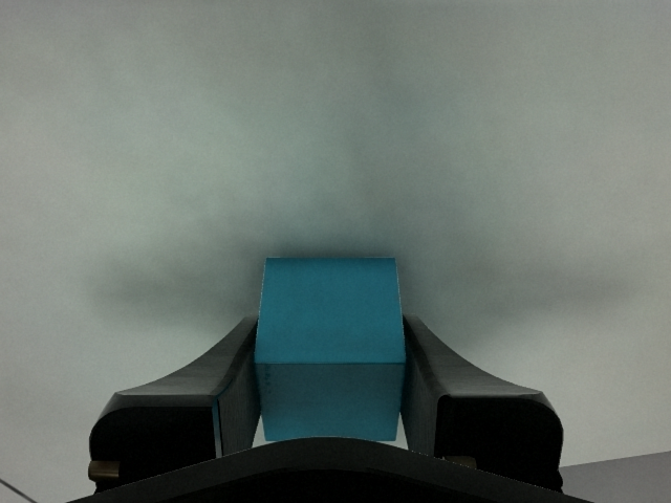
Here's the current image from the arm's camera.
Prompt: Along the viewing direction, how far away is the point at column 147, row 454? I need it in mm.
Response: Around 120 millimeters.

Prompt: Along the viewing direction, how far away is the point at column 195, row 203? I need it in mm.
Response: Around 175 millimeters.

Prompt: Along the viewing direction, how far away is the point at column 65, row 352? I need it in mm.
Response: Around 221 millimeters.

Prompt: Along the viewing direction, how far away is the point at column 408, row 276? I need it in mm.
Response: Around 195 millimeters.

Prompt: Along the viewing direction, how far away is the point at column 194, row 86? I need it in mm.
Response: Around 150 millimeters.

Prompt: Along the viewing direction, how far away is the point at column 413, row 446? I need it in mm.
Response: Around 159 millimeters.

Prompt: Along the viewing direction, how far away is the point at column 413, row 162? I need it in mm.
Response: About 166 millimeters from the camera.

